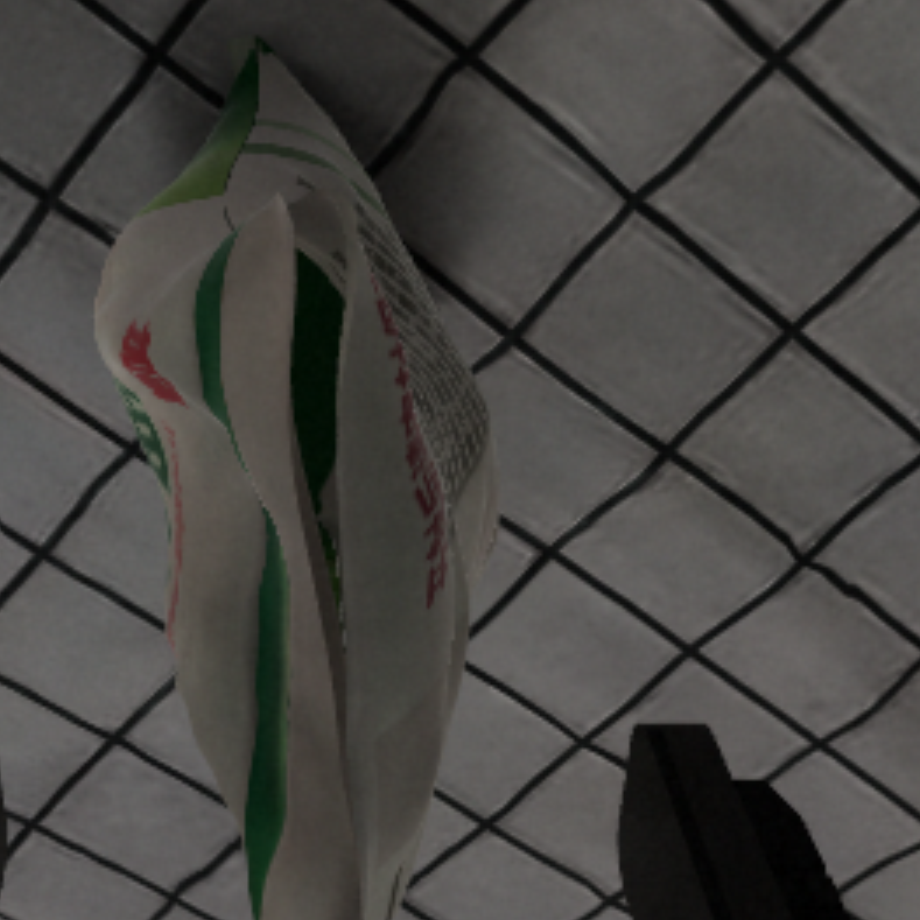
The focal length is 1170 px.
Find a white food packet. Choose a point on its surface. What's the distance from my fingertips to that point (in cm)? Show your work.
Where the fingertips would meet: at (312, 784), depth ≈ 12.5 cm
White food packet: at (379, 442), depth ≈ 11.9 cm
Forward = object depth - fingertip depth = 11.9 - 12.5 = -0.6 cm
Right of the fingertips ≈ 0.7 cm
Down from the fingertips ≈ -3.7 cm
Total distance = √(forward² + right² + down²) = √((-0.6)² + 0.7² + (-3.7)²) = 3.8 cm
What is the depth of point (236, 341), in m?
0.120
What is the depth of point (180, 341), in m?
0.133
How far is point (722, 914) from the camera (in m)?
0.098
